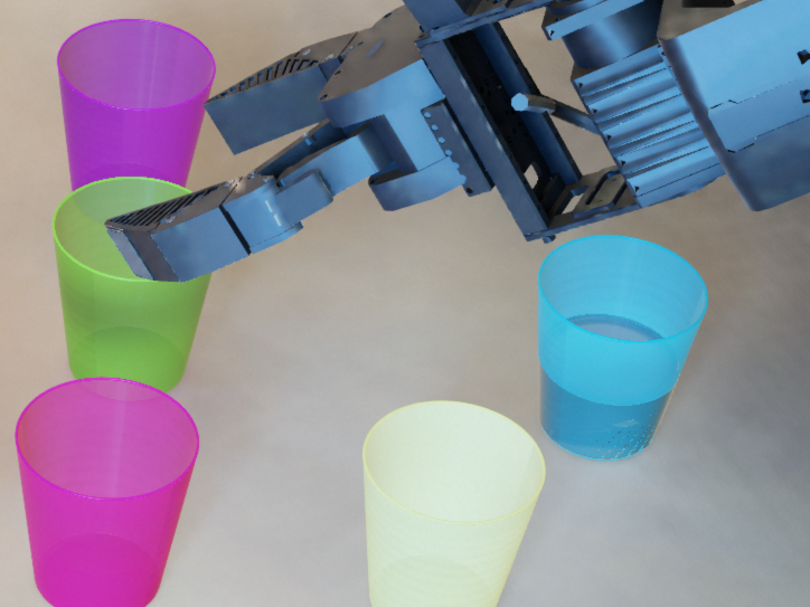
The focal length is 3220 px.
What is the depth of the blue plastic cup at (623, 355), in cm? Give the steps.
Physical size: about 10.2 cm
Edge pixels: (623, 235), (623, 459)
Size in pixels = 459 - 235 = 224 px
Depth = focal length * physical size / size in pixels = 3220 * 10.2 / 224 = 146.6 cm
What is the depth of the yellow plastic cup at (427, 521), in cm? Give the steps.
Physical size: about 6.9 cm
Edge pixels: (365, 524), (530, 517)
Size in pixels = sqrt((530 - 365)^2 + (524 - 517)^2) = 165 px
Depth = focal length * physical size / size in pixels = 3220 * 6.9 / 165 = 134.7 cm
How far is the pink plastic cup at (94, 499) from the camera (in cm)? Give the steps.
Physical size: about 6.9 cm
Edge pixels: (24, 509), (187, 486)
Size in pixels = sqrt((187 - 24)^2 + (509 - 486)^2) = 165 px
Depth = focal length * physical size / size in pixels = 3220 * 6.9 / 165 = 134.7 cm
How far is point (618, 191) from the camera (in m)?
1.265
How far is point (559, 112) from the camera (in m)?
1.317
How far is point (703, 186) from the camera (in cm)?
123.7
